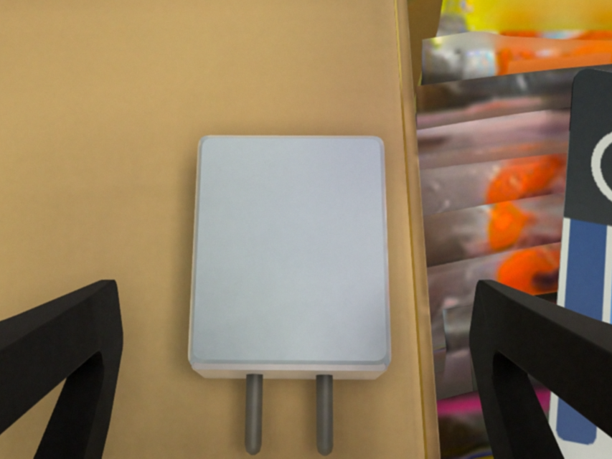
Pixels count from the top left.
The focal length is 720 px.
Estimate depth: the wall charger adapter at pixel (262, 230).
A) 16.8 centimeters
B) 24.6 centimeters
-> A
What's the additional depth of the surface at (40, 427) compared with the surface at (109, 384)?
A) 11.3 centimeters
B) 49.6 centimeters
C) 23.7 centimeters
D) 5.4 centimeters
-> D
What depth would a depth sensor at the camera report for the surface at (223, 379)?
A) 28.8 centimeters
B) 11.5 centimeters
C) 18.2 centimeters
D) 45.6 centimeters
-> C
Can you tell how far the surface at (440, 318) is from the camera?
A) 20.8 centimeters
B) 39.1 centimeters
C) 5.9 centimeters
D) 11.1 centimeters
-> A
Camera distance of the surface at (151, 77)?
A) 13.1 centimeters
B) 32.5 centimeters
C) 8.3 centimeters
D) 20.7 centimeters
-> D
Looking at this photo, what's the depth of the surface at (302, 282)?
A) 33.4 centimeters
B) 67.4 centimeters
C) 136.3 centimeters
D) 16.5 centimeters
-> D
What's the distance from my viewpoint to the surface at (310, 408)?
A) 37.6 centimeters
B) 18.1 centimeters
C) 78.2 centimeters
-> B
How far is the surface at (223, 379) away from the wall charger adapter at pixel (262, 230)?
A) 9.2 centimeters
B) 1.9 centimeters
C) 4.2 centimeters
-> C
